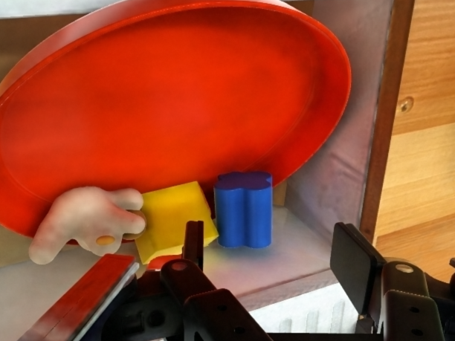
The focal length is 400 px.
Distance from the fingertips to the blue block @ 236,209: 72 millimetres.
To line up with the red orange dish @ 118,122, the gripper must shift left.
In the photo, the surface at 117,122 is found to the left of the gripper.
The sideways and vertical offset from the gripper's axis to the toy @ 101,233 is 82 millimetres left and 15 millimetres down.
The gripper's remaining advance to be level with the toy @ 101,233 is 39 millimetres.
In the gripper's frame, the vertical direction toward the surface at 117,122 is up.
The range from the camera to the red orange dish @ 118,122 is 186 millimetres.
